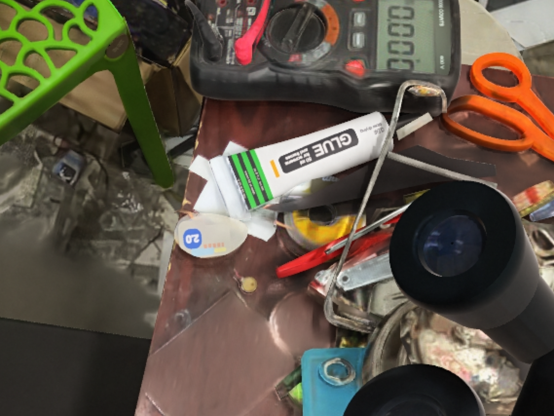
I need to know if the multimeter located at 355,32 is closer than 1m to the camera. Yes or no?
yes
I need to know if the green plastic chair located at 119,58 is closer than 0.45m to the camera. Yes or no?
no
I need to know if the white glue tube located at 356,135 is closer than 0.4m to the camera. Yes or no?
no
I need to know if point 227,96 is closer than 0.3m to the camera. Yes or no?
no
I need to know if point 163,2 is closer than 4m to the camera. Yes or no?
yes
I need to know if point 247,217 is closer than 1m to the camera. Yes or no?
yes
